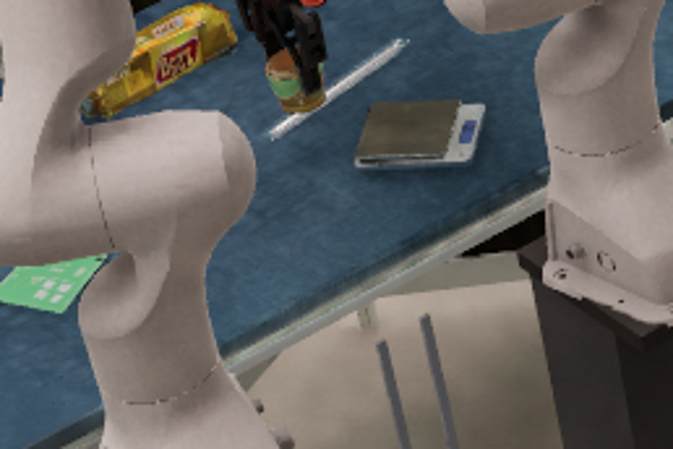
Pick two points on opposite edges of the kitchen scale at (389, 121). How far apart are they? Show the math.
True size ~ 12.3 cm
Edges: (362, 134), (479, 134)
Size in pixels = 479 - 362 = 117 px
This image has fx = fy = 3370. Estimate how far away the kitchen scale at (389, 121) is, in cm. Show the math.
Distance = focal length * true size / size in pixels = 3370 * 12.3 / 117 = 354.3 cm
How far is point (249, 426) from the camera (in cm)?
299.9
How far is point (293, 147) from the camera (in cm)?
352.0
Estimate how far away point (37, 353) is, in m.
3.297
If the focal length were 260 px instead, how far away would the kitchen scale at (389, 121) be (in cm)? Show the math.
Distance = focal length * true size / size in pixels = 260 * 12.3 / 117 = 27.3 cm
